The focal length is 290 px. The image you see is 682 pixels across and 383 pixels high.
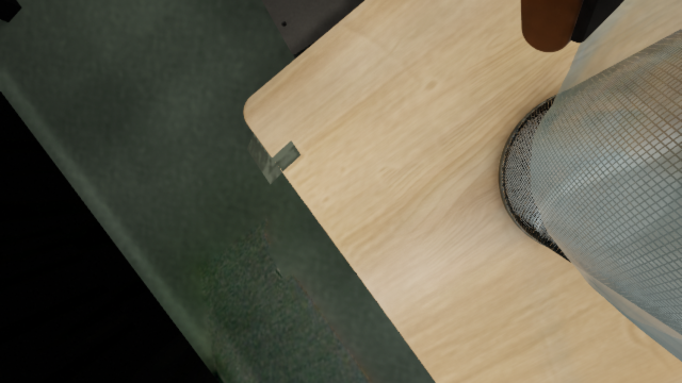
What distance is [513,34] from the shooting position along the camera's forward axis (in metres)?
0.328

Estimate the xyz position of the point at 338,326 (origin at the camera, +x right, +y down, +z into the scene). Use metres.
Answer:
(-0.010, 0.486, 1.052)

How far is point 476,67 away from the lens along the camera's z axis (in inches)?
13.24

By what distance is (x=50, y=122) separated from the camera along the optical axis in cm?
110.4

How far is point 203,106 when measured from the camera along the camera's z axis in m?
1.020

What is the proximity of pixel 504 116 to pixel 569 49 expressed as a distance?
0.312ft

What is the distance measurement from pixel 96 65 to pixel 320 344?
1296 mm

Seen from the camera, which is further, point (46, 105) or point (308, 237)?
point (46, 105)

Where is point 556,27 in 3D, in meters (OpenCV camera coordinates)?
(0.065, -0.049, 0.088)

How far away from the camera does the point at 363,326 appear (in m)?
1.040

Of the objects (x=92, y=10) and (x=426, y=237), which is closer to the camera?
(x=426, y=237)

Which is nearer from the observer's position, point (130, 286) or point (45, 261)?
point (45, 261)

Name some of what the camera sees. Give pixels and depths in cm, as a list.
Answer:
- dark grey mesh trash bin [519,126]: 32.8 cm

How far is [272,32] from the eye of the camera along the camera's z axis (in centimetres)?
96.0

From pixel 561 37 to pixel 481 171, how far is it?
27.9 centimetres

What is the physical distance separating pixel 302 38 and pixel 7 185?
1.039 metres

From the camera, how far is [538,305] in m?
0.359

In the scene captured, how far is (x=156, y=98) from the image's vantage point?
1038 mm
